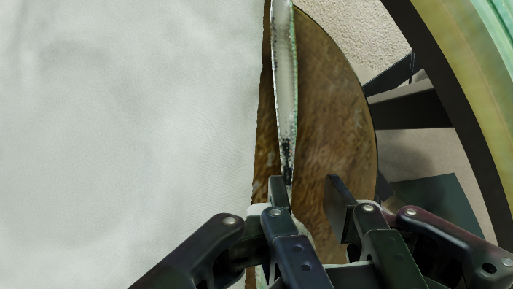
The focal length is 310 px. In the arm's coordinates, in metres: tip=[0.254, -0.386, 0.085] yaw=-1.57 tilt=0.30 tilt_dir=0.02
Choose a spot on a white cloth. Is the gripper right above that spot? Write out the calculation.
White cloth: pixel (84, 180)
Spot straight below the gripper: (294, 183)
Error right in the image ≈ -0.141 m
Error up in the image ≈ 0.000 m
Image right, in the arm's axes = (cos(yaw), sin(yaw)) = (cos(-1.57), sin(-1.57)) = (0.001, -1.000)
Image up, in the arm's axes = (-sin(yaw), cos(yaw)) = (1.000, 0.001)
Move = error right * image right + error up * image up = -0.141 * (0.001, -1.000) + 0.000 * (1.000, 0.001) = (0.000, 0.141) m
New position = tip + move = (0.254, -0.386) + (0.000, 0.141) = (0.254, -0.245) m
Length of the move = sqrt(0.000^2 + 0.141^2) = 0.141 m
Lined up (within 0.02 m)? 0.141 >= 0.02, so no
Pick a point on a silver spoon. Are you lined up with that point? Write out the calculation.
Silver spoon: pixel (288, 33)
Spot straight below the gripper: (294, 183)
Error right in the image ≈ -0.004 m
Error up in the image ≈ 0.096 m
Image right, in the arm's axes = (cos(yaw), sin(yaw)) = (cos(-1.57), sin(-1.57)) = (0.001, -1.000)
Image up, in the arm's axes = (-sin(yaw), cos(yaw)) = (1.000, 0.001)
Move = error right * image right + error up * image up = -0.004 * (0.001, -1.000) + 0.096 * (1.000, 0.001) = (0.096, 0.004) m
New position = tip + move = (0.254, -0.386) + (0.096, 0.004) = (0.350, -0.382) m
Length of the move = sqrt(0.096^2 + 0.004^2) = 0.096 m
Lined up (within 0.02 m)? 0.096 >= 0.02, so no
